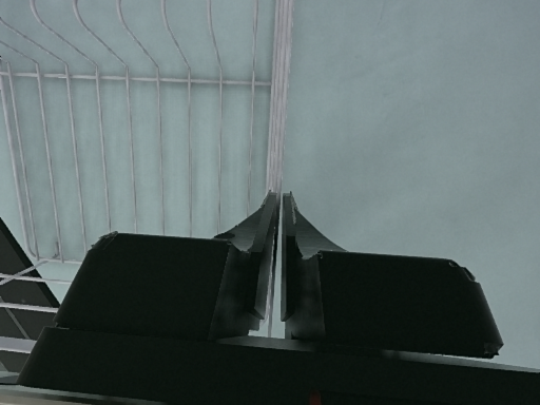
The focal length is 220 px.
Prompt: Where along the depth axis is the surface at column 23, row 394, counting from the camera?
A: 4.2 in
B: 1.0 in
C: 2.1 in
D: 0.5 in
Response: B

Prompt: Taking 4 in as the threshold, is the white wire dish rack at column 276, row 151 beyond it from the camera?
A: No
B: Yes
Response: B

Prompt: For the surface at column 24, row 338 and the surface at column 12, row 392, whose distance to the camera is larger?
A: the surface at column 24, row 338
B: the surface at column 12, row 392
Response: A

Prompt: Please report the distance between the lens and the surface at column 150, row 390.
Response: 0.8 in.

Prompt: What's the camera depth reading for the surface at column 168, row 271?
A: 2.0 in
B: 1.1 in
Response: B

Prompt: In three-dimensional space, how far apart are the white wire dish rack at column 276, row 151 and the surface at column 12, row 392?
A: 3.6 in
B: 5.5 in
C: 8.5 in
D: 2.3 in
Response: B

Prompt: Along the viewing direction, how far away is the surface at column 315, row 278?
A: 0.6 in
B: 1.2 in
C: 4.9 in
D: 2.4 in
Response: B

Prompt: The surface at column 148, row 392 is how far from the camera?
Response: 0.8 in.

